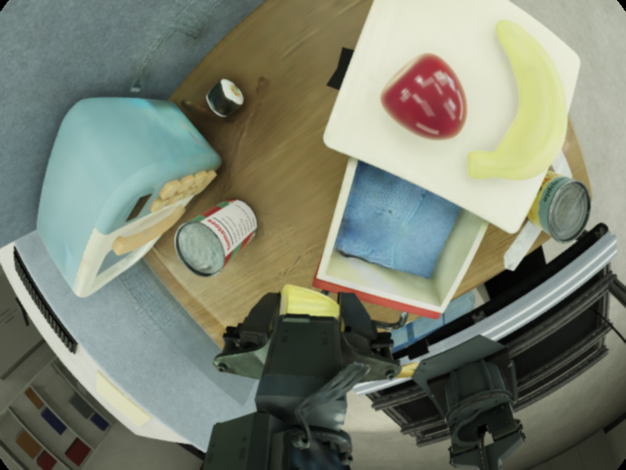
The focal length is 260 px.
Measured from the camera, the closer of the spot at (187, 254) and the yellow toy banana at (527, 133) is the yellow toy banana at (527, 133).
As for the open drawer at (411, 291) and the red toy fruit at (430, 99), the farther away is the open drawer.
A string stretched from the spot at (384, 223) to the spot at (271, 436) would measure 0.197 metres.
The distance between the lens and the spot at (340, 414) is 0.076 metres.
The picture puts the spot at (484, 83) at a depth of 0.117 metres.
Of the spot at (271, 436) and the spot at (582, 246), the one nearer the lens is the spot at (271, 436).
The spot at (46, 254) is at a depth of 0.277 metres.
The spot at (384, 223) sits 0.230 metres from the camera.
